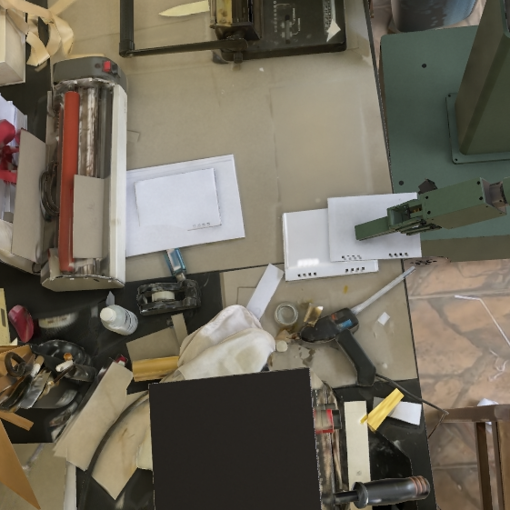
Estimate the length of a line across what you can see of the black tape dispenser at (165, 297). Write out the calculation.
Actual size ≈ 10.4 cm
Edge pixels: (137, 301), (198, 293)
Size in the image = √((198 - 137)² + (301 - 293)²) = 62 px
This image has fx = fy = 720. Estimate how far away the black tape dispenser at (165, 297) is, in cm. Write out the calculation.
Distance from the camera = focal length · actual size / size in the image = 720 · 10.4 / 62 = 120.8 cm
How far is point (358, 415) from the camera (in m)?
1.108
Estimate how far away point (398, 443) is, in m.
1.123
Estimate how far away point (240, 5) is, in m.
1.239
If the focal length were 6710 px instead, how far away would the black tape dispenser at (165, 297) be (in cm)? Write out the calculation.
Distance from the camera = focal length · actual size / size in the image = 6710 · 10.4 / 62 = 1125.5 cm
